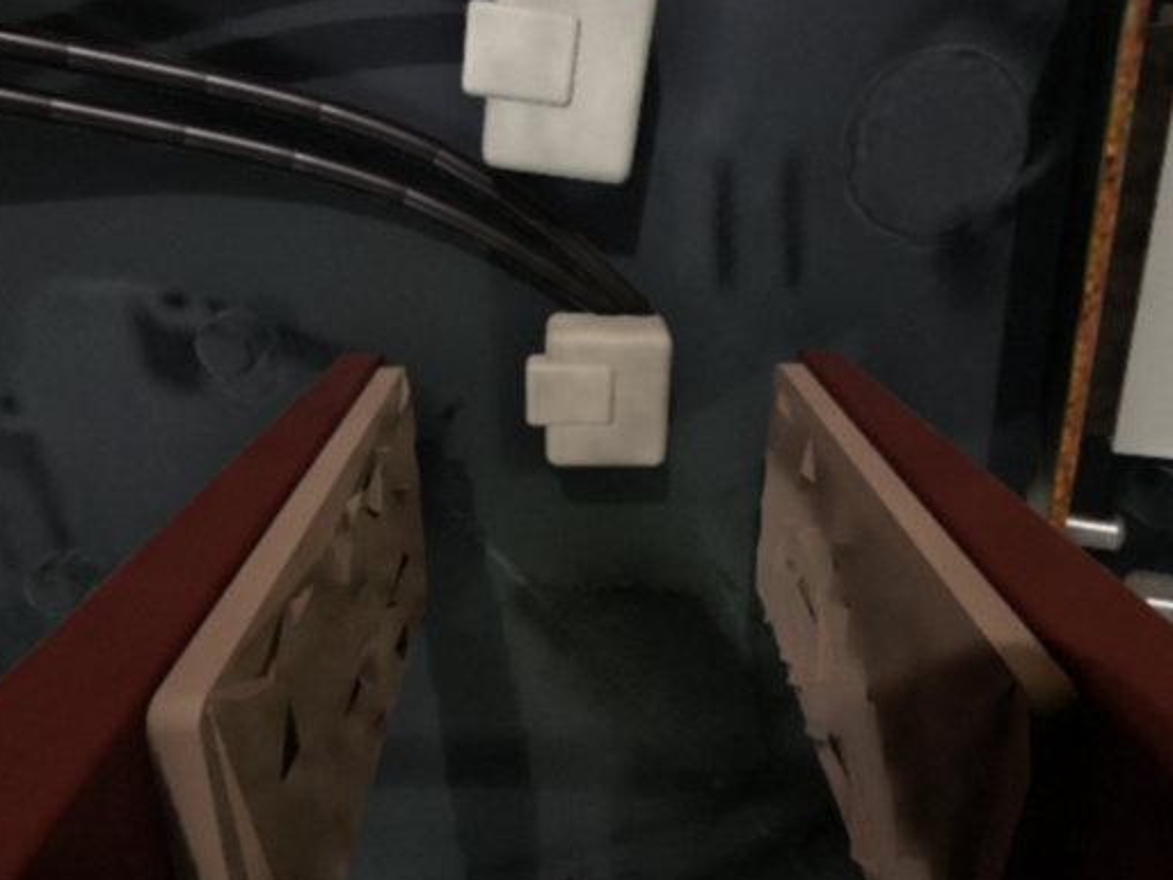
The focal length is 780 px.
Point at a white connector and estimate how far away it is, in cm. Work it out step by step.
Location: (584, 414)
Opposite edges: (599, 316), (599, 466)
Size in the image = 466 - 316 = 150 px
Real size ≈ 1.4 cm
Depth = focal length · real size / size in the image = 780 · 1.4 / 150 = 7.3 cm
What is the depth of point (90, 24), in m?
0.067
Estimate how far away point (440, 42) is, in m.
0.068
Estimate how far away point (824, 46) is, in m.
0.069
